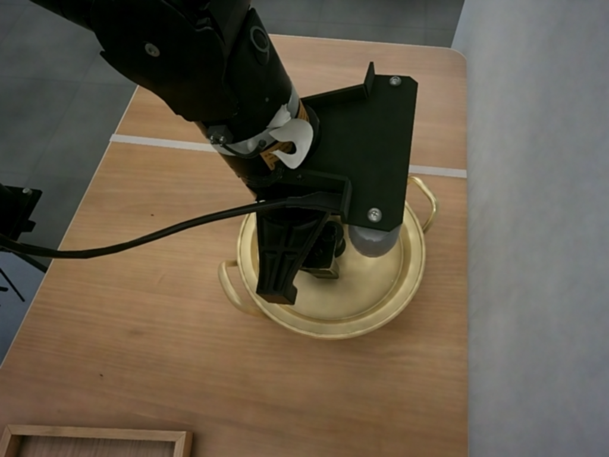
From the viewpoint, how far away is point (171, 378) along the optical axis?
394mm

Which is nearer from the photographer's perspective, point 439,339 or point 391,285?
point 391,285

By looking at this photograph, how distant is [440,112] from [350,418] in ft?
1.267

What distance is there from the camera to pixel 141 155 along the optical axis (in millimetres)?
522

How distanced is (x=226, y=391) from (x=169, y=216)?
0.208 m

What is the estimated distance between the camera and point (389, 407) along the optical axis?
375 mm

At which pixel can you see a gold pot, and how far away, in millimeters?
[242, 304], 334 millimeters

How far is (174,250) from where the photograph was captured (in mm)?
457

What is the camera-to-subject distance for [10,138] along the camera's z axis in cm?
152.1

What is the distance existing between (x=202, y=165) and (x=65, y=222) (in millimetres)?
1061

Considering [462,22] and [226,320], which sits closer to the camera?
[226,320]

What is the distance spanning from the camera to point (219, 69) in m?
0.169

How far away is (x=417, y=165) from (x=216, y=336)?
30.3 cm

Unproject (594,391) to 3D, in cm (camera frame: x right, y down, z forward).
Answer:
(14.0, 7.9, 19.9)

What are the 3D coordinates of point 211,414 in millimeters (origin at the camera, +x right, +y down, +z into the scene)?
(-86, 171, 378)

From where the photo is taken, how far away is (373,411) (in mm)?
374

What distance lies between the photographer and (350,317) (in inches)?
13.69

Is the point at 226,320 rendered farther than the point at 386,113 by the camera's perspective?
Yes
